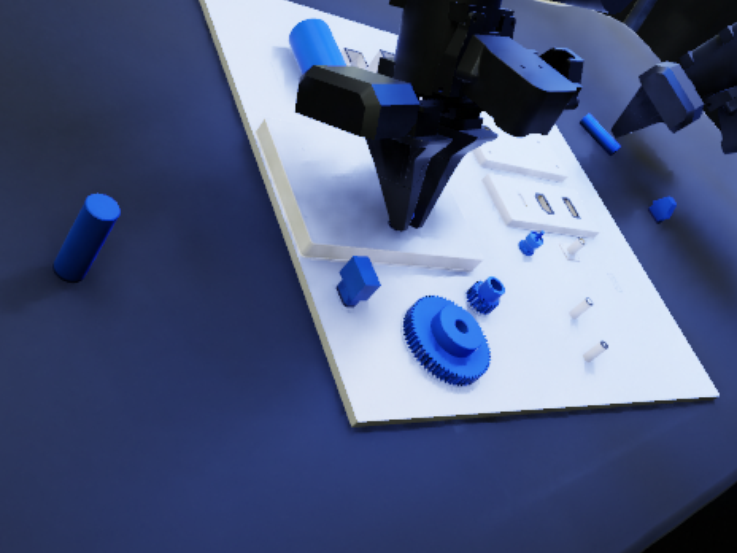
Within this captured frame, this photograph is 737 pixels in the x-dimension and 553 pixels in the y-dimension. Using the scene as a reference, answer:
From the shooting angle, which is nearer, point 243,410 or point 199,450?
point 199,450

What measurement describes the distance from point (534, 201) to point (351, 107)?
0.298 meters

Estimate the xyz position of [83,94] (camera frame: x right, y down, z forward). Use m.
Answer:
(-0.169, -0.108, 0.496)

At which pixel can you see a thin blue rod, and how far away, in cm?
[586, 123], 88.4 cm

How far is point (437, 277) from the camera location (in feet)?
1.872

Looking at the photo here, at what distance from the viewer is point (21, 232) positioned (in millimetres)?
412

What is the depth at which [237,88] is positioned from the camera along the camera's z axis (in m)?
0.574

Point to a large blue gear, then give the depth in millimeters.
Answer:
[429,339], 510 millimeters

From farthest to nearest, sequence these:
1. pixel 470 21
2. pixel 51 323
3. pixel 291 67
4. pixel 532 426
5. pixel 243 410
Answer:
1. pixel 291 67
2. pixel 532 426
3. pixel 470 21
4. pixel 243 410
5. pixel 51 323

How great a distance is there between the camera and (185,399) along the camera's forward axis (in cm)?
40.6

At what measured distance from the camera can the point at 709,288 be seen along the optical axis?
2.701 ft

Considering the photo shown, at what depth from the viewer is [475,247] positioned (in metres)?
0.594

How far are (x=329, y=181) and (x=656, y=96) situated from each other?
0.367 m

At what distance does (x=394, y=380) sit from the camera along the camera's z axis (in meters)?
0.486

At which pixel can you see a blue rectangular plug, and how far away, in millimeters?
[361,278], 484 millimeters

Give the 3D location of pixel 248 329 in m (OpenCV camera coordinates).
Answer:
(-0.065, 0.029, 0.456)

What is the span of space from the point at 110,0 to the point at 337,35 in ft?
0.659

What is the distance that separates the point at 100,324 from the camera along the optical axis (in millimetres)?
405

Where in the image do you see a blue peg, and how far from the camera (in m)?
[92, 213], 0.378 m

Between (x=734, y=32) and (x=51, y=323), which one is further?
(x=734, y=32)

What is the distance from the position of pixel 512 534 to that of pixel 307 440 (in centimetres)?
13.4
